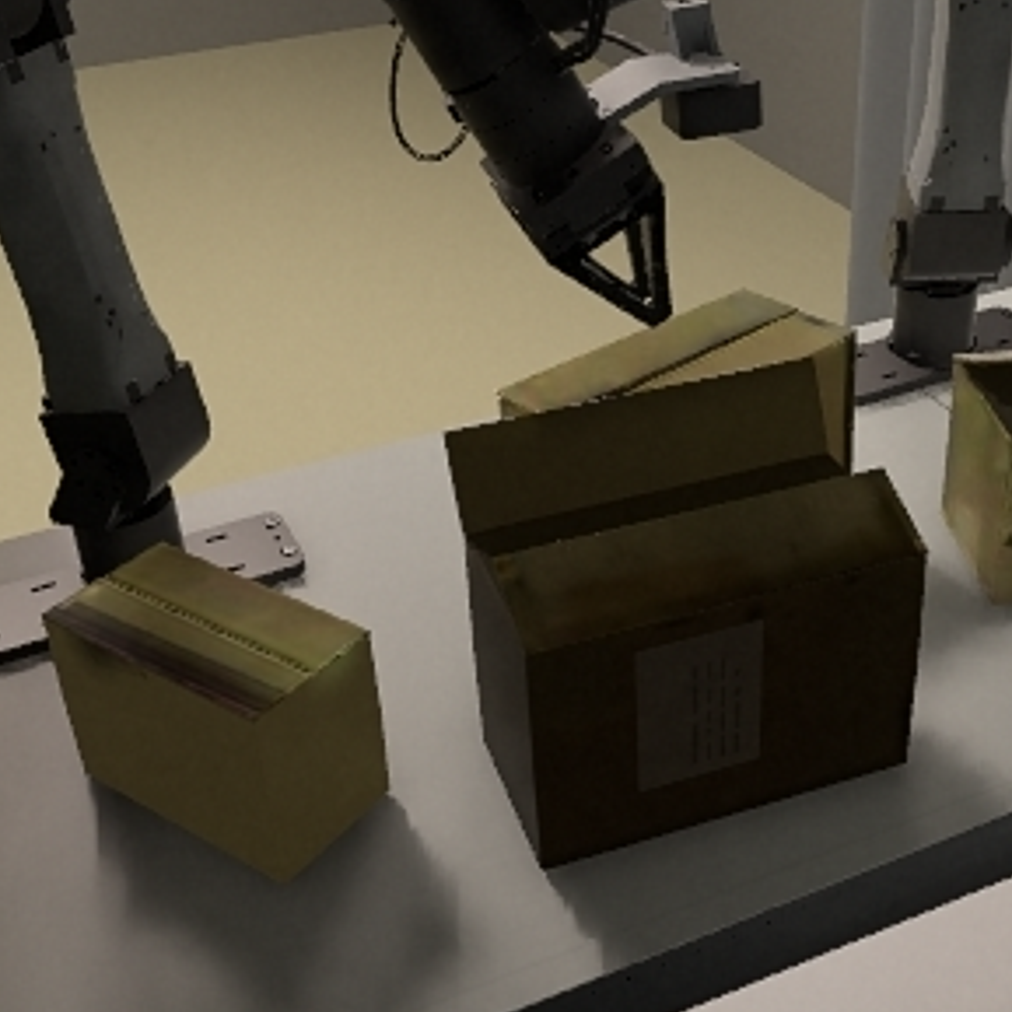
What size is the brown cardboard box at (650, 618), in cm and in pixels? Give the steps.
Real span ≈ 22.9 cm
Edge pixels: (472, 655), (927, 561)
Span in the image = √((927 - 472)² + (655 - 561)²) = 465 px
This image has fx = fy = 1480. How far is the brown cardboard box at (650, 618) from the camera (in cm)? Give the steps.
Distance = focal length · real span / span in the image = 1480 · 22.9 / 465 = 72.9 cm
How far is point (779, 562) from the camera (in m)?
0.696
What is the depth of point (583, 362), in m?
0.903
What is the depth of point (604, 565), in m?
0.684
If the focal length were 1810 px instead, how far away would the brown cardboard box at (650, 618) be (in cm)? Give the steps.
Distance = focal length · real span / span in the image = 1810 · 22.9 / 465 = 89.1 cm
